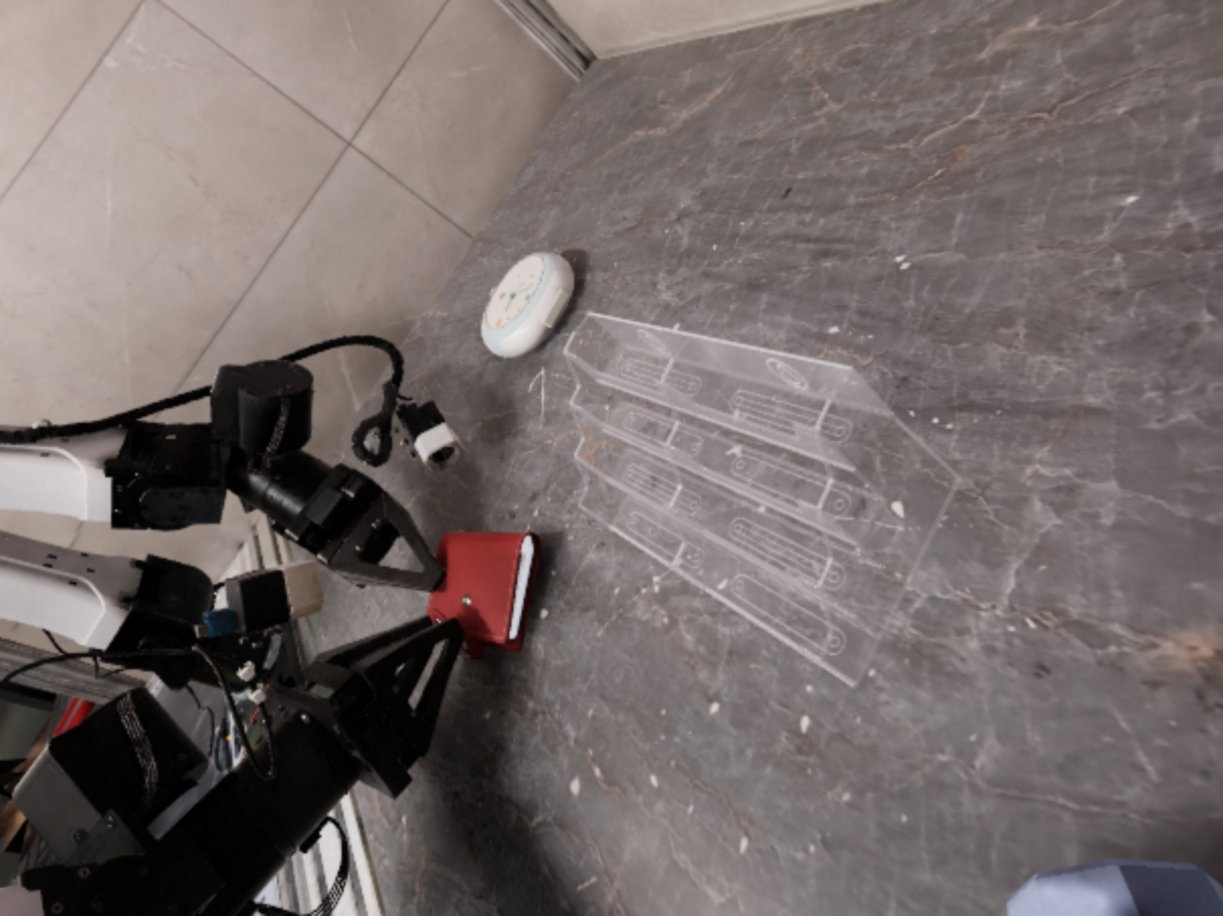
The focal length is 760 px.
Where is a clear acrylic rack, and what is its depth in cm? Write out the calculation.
Location: (700, 506)
Endpoints: (568, 341), (917, 569)
Apparent size = √((917 - 568)² + (569 - 341)²) = 417 px
Real size ≈ 22.6 cm
Distance = focal length · real size / apparent size = 760 · 22.6 / 417 = 41.2 cm
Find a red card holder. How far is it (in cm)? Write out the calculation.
Location: (490, 619)
Endpoints: (470, 656), (492, 531)
Apparent size = √((492 - 470)² + (656 - 531)²) = 127 px
Real size ≈ 8.8 cm
Distance = focal length · real size / apparent size = 760 · 8.8 / 127 = 52.7 cm
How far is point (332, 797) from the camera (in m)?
0.435
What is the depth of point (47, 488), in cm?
56.2
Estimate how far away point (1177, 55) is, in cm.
37.3
